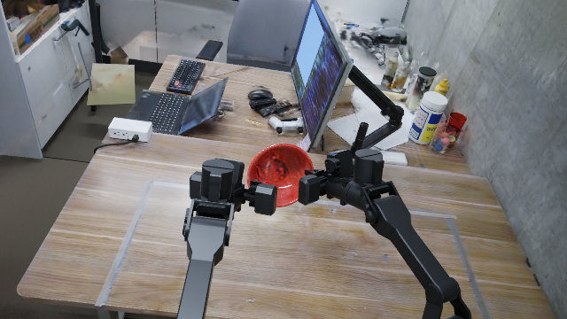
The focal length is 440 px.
What distance is the white wipes canister near 420,125 from the camera at? No need to be exact. Write numbers in words.
six feet
how far away is the translucent bottle near 389,75 from the camera in this shot
No need to be exact. Write numbers in words.
eight feet
does the camera sit more than 5 feet from the white game controller near 297,126
yes
How far away from the viewer does the black laptop near 169,107 sit? No need to be exact. Write numbers in words.
six feet
